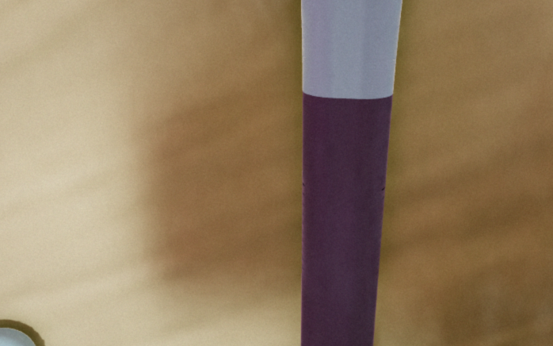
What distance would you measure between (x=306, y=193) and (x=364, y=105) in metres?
0.02

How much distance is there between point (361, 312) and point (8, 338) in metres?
0.09

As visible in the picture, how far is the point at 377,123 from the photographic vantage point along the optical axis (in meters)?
0.11

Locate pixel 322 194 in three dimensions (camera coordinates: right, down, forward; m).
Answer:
(0.008, 0.004, 0.116)

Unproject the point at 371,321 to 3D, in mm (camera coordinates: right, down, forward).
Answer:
(18, 27, 123)

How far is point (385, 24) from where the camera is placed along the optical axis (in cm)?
10.6

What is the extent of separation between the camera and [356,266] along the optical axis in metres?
0.12

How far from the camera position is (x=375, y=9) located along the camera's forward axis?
105 mm

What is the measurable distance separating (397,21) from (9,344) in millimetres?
119

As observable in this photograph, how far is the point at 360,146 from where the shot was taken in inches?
4.42

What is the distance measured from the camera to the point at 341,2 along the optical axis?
10.6 centimetres

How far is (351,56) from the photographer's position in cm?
10.8

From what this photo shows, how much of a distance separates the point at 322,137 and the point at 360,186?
1.1 cm

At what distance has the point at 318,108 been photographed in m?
0.11

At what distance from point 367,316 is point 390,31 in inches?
2.00

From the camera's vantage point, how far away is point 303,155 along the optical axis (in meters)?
0.12

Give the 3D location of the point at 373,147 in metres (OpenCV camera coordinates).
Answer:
(0.016, -0.004, 0.112)
